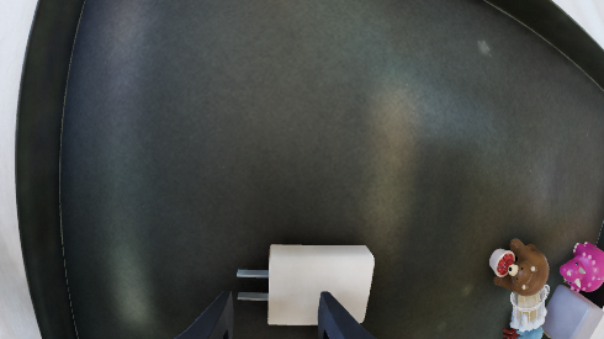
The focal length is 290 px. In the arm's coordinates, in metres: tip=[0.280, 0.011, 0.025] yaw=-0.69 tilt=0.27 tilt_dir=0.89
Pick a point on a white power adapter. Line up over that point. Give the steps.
White power adapter: at (293, 305)
Spot straight below the gripper: (275, 292)
Offset right in the image ~ 0.008 m
Offset up in the image ~ -0.006 m
Image right, in the arm's axes = (cos(yaw), sin(yaw)) = (cos(-0.69), sin(-0.69)) = (0.771, -0.637)
Image up, in the arm's axes = (-sin(yaw), cos(yaw)) = (0.637, 0.771)
Move = offset right * image right + offset up * image up = 0.008 * (0.771, -0.637) + (-0.006) * (0.637, 0.771) = (0.002, -0.010) m
New position = tip + move = (0.280, 0.011) + (0.002, -0.010) = (0.282, 0.001) m
Distance to move = sqrt(0.002**2 + (-0.010)**2) = 0.010 m
Lined up before the move (within 0.02 m)? 0.010 < 0.02, so yes
